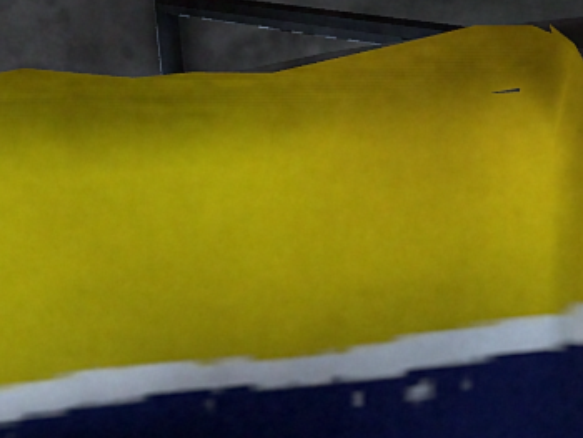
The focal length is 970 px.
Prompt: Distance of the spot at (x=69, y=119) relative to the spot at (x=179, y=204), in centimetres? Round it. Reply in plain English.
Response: As the crow flies, the spot at (x=179, y=204) to the spot at (x=69, y=119) is 2 cm.

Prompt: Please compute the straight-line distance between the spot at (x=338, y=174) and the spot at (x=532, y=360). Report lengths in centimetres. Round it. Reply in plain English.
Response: The segment joining the spot at (x=338, y=174) and the spot at (x=532, y=360) has a length of 5 cm.

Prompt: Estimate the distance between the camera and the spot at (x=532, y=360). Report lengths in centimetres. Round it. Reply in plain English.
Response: The spot at (x=532, y=360) lies at roughly 18 cm from the camera.

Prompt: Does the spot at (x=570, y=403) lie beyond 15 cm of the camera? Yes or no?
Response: yes

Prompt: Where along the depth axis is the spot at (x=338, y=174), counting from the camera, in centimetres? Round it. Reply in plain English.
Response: The spot at (x=338, y=174) sits 17 cm from the camera.

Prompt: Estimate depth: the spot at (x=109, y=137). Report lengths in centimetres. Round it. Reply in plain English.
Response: In this image, the depth of the spot at (x=109, y=137) is roughly 16 cm.

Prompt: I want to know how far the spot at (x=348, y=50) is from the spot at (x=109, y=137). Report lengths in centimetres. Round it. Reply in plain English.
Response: The distance separating the spot at (x=348, y=50) and the spot at (x=109, y=137) is roughly 5 cm.

